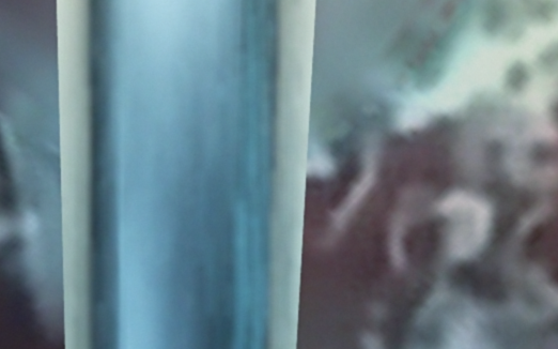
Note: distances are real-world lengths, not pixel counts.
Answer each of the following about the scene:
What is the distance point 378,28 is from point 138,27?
236mm

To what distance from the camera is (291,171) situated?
6.8 centimetres

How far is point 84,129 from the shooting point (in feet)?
0.21

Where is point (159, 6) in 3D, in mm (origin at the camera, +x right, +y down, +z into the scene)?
(-8, -11, 61)

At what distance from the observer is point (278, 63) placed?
6.3 cm

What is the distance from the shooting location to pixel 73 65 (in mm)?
65

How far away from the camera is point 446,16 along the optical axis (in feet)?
0.95

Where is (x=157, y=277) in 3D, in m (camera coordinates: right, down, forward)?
(-0.009, 0.007, 0.067)

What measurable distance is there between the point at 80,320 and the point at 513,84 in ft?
0.81

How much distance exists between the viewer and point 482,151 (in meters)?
0.31

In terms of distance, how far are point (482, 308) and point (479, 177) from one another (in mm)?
47

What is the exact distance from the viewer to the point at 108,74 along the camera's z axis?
62 mm

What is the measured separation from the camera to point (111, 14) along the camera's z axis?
0.200ft

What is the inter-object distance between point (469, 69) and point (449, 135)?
0.02 m

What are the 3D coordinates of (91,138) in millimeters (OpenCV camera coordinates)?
(-13, -2, 64)

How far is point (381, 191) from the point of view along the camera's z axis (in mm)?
311
